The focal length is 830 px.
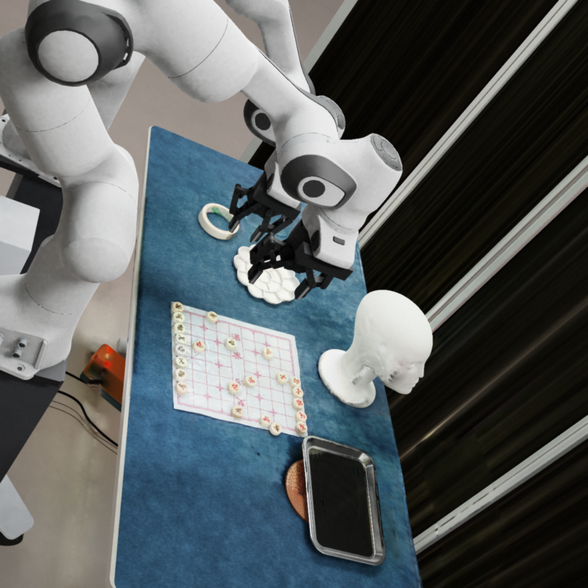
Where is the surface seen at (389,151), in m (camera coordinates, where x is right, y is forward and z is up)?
(0.141, 1.218, 0.210)

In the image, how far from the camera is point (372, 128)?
93.73 inches

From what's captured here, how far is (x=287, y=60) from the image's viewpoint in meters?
1.548

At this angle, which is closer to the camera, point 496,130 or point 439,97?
point 496,130

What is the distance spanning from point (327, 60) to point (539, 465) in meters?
1.420

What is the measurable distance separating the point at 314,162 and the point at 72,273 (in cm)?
38.0

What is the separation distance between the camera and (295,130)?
47.63 inches

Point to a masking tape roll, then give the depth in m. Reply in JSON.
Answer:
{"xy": [205, 226], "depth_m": 1.903}

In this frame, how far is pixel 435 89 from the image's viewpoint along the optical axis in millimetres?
2214

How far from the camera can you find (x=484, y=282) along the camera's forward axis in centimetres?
178.4

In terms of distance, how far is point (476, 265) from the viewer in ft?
5.953

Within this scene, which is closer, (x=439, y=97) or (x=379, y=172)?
(x=379, y=172)

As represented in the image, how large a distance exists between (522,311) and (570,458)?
31.8 centimetres

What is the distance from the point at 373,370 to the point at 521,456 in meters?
0.341

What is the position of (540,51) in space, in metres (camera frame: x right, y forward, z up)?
(0.584, 1.952, 0.573)

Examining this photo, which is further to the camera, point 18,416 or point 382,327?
point 382,327

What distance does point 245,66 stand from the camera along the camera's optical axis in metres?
1.057

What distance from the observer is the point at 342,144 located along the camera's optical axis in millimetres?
1196
